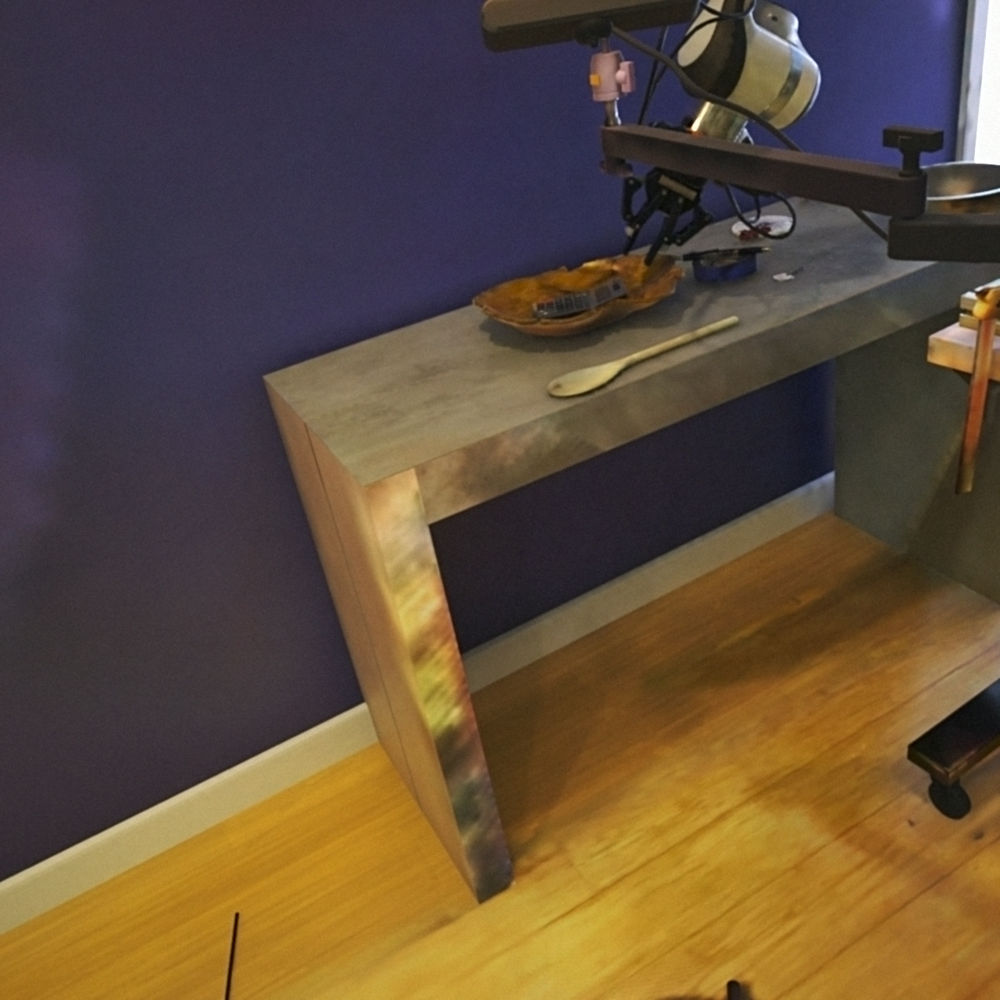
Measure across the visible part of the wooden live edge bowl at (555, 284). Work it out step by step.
Actual size ≈ 28.5 cm
Opposite edges: (495, 319), (686, 269)
Size in the image = sqrt((686 - 495)^2 + (319 - 269)^2) = 197 px
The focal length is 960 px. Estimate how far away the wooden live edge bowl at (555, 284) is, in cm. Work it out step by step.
Distance = focal length * actual size / size in the image = 960 * 28.5 / 197 = 138.9 cm
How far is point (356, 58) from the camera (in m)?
1.327
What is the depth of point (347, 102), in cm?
134.4
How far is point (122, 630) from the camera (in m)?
1.483
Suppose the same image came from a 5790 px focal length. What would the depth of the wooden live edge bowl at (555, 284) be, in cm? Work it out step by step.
Distance = focal length * actual size / size in the image = 5790 * 28.5 / 197 = 837.6 cm
